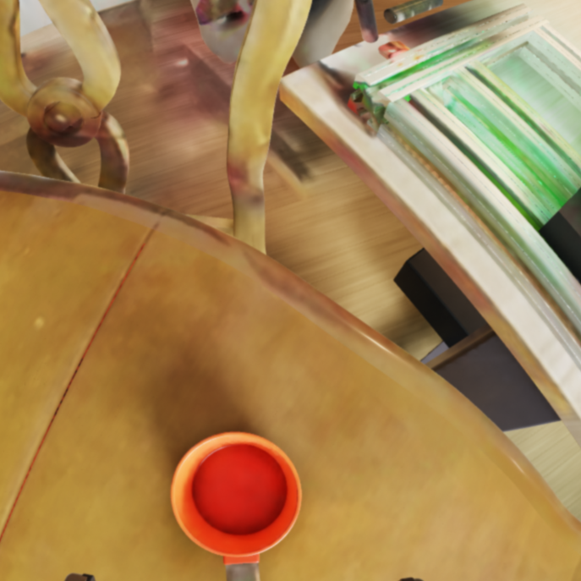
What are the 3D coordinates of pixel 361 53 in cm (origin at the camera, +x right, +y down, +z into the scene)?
(6.6, -21.0, 35.6)

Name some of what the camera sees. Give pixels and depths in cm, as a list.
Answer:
- red measuring cup (242, 479): 20.4 cm

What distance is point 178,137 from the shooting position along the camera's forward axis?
121.4cm

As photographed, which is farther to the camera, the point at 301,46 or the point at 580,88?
the point at 301,46

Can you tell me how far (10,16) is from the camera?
269 millimetres

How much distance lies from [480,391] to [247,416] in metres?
0.256

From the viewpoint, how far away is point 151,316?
0.233 metres

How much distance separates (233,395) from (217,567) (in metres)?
0.090

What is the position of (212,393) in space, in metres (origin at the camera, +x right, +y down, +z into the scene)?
(-0.039, 0.053, 0.221)

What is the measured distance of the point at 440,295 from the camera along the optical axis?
2.717ft

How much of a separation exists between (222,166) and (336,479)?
1.087m

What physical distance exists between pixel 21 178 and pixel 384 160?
0.261m

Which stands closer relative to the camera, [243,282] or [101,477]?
[101,477]

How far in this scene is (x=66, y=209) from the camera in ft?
0.834

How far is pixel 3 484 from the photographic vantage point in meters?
0.192

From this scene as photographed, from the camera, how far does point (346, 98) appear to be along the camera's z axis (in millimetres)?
334

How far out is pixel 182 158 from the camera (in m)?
1.186

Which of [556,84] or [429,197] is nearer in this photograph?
[429,197]
